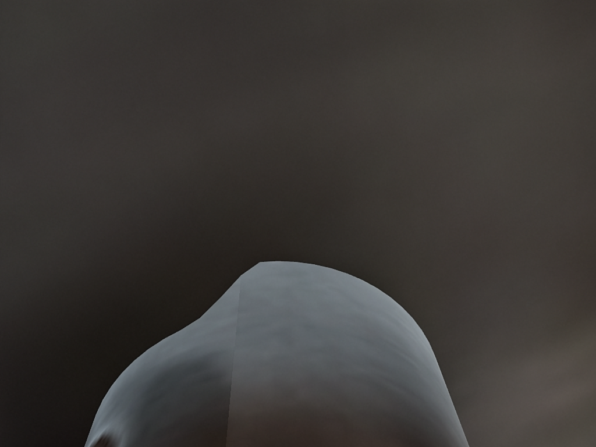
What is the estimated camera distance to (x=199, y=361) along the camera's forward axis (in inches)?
3.70

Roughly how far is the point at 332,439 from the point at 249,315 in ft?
0.094

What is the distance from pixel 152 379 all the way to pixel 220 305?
0.054ft

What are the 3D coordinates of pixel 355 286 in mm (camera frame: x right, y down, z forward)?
(10, 11, 116)

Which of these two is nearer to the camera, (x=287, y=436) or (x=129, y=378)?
(x=287, y=436)

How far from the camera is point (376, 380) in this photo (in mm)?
92

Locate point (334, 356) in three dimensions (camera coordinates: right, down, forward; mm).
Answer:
(5, 18, 94)

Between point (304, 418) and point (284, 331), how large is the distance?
19mm

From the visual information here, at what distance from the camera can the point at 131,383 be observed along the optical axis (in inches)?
3.91

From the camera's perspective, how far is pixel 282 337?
0.096m

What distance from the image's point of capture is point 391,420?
85 mm

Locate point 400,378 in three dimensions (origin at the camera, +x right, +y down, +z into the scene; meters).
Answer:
(0.015, 0.022, 0.096)

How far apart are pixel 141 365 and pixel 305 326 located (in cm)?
2.6

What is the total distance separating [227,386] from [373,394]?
0.75 inches

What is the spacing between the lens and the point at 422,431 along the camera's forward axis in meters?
0.087

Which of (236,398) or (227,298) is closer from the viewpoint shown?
(236,398)

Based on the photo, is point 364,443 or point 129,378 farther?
point 129,378

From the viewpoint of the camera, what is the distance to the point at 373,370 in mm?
94

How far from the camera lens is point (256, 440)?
3.03 inches

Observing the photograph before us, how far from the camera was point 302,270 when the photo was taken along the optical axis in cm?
11.5
